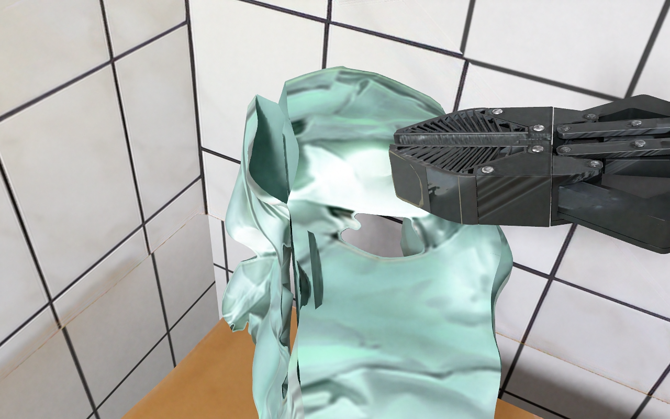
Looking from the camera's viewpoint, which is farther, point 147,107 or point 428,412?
point 147,107

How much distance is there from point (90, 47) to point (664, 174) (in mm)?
790

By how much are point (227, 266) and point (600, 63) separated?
35.57 inches

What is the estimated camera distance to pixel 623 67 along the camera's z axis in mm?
718

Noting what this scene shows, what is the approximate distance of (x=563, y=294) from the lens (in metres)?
0.953

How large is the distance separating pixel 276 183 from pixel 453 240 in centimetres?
12.1

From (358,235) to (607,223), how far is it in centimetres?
87.7

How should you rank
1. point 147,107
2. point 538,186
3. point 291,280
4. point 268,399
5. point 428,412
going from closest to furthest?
point 538,186 < point 428,412 < point 268,399 < point 147,107 < point 291,280

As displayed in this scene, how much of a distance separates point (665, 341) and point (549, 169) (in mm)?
838

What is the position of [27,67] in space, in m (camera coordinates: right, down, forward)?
(-0.391, -0.180, 0.745)

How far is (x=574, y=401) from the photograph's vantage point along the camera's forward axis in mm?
1080

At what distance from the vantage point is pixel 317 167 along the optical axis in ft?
0.925

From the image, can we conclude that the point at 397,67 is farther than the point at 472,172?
Yes

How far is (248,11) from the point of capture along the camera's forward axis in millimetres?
925

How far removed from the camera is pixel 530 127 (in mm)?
258

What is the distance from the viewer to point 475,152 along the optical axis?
253 mm

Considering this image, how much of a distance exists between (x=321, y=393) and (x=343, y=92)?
0.164 m

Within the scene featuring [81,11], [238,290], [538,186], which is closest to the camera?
[538,186]

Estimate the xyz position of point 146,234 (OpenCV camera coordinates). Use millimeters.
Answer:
(-352, 47, 1095)

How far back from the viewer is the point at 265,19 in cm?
91.9

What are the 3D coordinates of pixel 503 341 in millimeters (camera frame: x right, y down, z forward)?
(309, 242, 1077)

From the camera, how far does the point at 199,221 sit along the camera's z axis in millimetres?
1248

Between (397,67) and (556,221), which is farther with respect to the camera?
(397,67)
